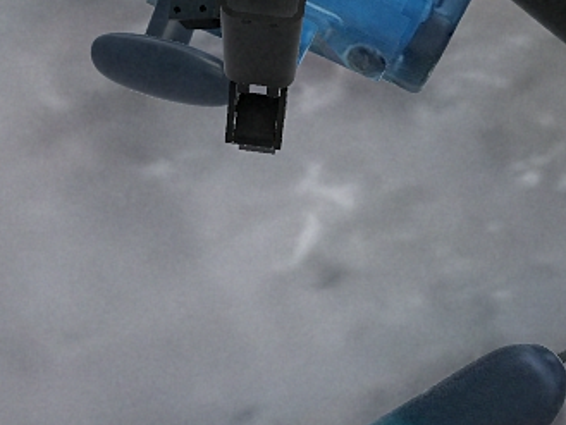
Prompt: What distance is pixel x=429, y=55 from the camera at? Give it in m. Leave out the unit.
Response: 1.4

Prompt: How far back from the lens is pixel x=138, y=76? Give it in m. Leave out the unit.
Response: 1.4

Prompt: Pixel x=267, y=49 or pixel x=332, y=35, farther from camera?
Response: pixel x=332, y=35

Prompt: From the camera, how far is pixel x=413, y=422? Give it in m. Leave out the unit.
Response: 1.3

